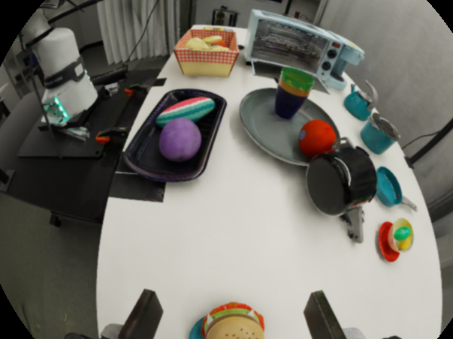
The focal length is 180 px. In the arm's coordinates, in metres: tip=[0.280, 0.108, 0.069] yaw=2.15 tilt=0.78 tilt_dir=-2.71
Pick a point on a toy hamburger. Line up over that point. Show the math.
Toy hamburger: pixel (224, 337)
Where the gripper would land: (218, 280)
Gap right in the image ≈ 0.002 m
Gap up in the image ≈ -0.062 m
Image right, in the arm's axes = (cos(yaw), sin(yaw)) = (cos(2.15), sin(2.15)) = (-0.547, 0.837)
Image up, in the arm's axes = (-sin(yaw), cos(yaw)) = (-0.837, -0.547)
Move = gap right · image right + gap up · image up = 0.002 · (-0.547, 0.837) + (-0.062) · (-0.837, -0.547) = (0.051, 0.036) m
Goal = tip + move = (0.280, 0.108) + (0.051, 0.036) = (0.331, 0.144) m
Length of the move = √(0.051² + 0.036²) = 0.062 m
Lined up before moving (within 0.02 m)? 0.062 ≥ 0.02, so no
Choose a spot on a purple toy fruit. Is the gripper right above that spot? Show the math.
Purple toy fruit: pixel (175, 148)
Where the gripper would land: (218, 280)
Gap right in the image ≈ -0.077 m
Gap up in the image ≈ 0.187 m
Image right, in the arm's axes = (cos(yaw), sin(yaw)) = (cos(2.15), sin(2.15)) = (-0.547, 0.837)
Image up, in the arm's axes = (-sin(yaw), cos(yaw)) = (-0.837, -0.547)
Move = gap right · image right + gap up · image up = -0.077 · (-0.547, 0.837) + 0.187 · (-0.837, -0.547) = (-0.114, -0.167) m
Goal = tip + move = (0.280, 0.108) + (-0.114, -0.167) = (0.166, -0.059) m
Length of the move = √((-0.114)² + (-0.167)²) = 0.202 m
Lined up (within 0.02 m)? 0.202 ≥ 0.02, so no
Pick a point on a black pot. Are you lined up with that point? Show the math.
Black pot: pixel (354, 183)
Where the gripper would land: (218, 280)
Gap right in the image ≈ 0.183 m
Gap up in the image ≈ 0.115 m
Image right, in the arm's axes = (cos(yaw), sin(yaw)) = (cos(2.15), sin(2.15)) = (-0.547, 0.837)
Image up, in the arm's axes = (-sin(yaw), cos(yaw)) = (-0.837, -0.547)
Move = gap right · image right + gap up · image up = 0.183 · (-0.547, 0.837) + 0.115 · (-0.837, -0.547) = (-0.196, 0.090) m
Goal = tip + move = (0.280, 0.108) + (-0.196, 0.090) = (0.084, 0.198) m
Length of the move = √((-0.196)² + 0.090²) = 0.216 m
Lined up (within 0.02 m)? 0.216 ≥ 0.02, so no
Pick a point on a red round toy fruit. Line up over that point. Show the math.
Red round toy fruit: pixel (314, 130)
Where the gripper would land: (218, 280)
Gap right in the image ≈ 0.168 m
Gap up in the image ≈ 0.248 m
Image right, in the arm's axes = (cos(yaw), sin(yaw)) = (cos(2.15), sin(2.15)) = (-0.547, 0.837)
Image up, in the arm's axes = (-sin(yaw), cos(yaw)) = (-0.837, -0.547)
Move = gap right · image right + gap up · image up = 0.168 · (-0.547, 0.837) + 0.248 · (-0.837, -0.547) = (-0.299, 0.005) m
Goal = tip + move = (0.280, 0.108) + (-0.299, 0.005) = (-0.019, 0.113) m
Length of the move = √((-0.299)² + 0.005²) = 0.299 m
Lined up before moving (within 0.02 m)? 0.299 ≥ 0.02, so no
